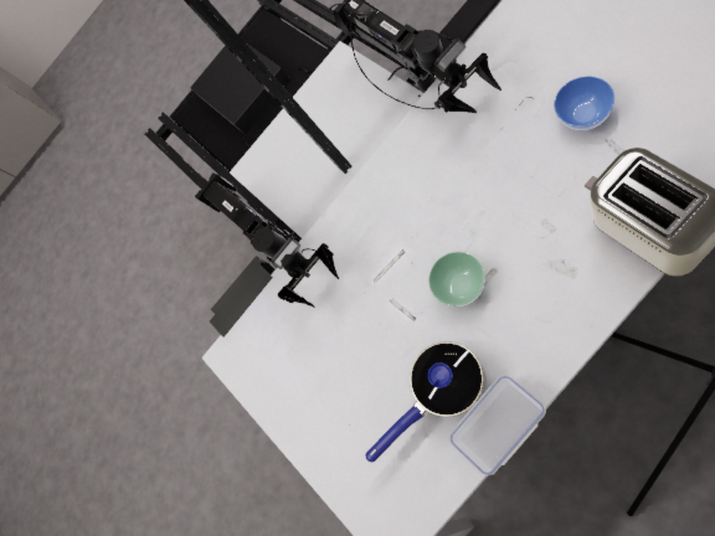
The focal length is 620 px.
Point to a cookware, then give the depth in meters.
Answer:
(451, 370), 1.309 meters

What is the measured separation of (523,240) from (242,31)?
128.3 centimetres

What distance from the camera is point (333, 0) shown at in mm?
2916

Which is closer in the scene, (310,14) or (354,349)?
(354,349)

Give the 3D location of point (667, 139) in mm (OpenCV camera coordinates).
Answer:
(692, -288, 1417)

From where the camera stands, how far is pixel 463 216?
154.3 centimetres

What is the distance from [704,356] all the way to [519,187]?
91.4 centimetres

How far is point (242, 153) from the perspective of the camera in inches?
77.83

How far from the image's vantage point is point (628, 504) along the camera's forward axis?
189.1 cm

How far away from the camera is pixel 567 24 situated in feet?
5.221

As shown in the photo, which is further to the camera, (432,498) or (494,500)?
(494,500)

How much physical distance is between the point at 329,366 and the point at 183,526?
1298mm

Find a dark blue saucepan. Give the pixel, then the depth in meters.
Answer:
[407,418], 1.361 meters

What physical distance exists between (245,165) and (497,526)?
1395 mm

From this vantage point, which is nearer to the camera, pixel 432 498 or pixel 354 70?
pixel 432 498

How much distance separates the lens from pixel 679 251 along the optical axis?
1.171 m

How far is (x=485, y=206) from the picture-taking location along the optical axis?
152.9cm

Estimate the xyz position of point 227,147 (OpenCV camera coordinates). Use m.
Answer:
(-0.423, -0.394, 2.008)

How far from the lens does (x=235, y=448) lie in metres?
2.426

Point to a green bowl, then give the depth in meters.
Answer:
[462,274], 1.492 meters

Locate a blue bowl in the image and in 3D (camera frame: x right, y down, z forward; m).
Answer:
(585,99), at (0.542, -0.402, 1.505)
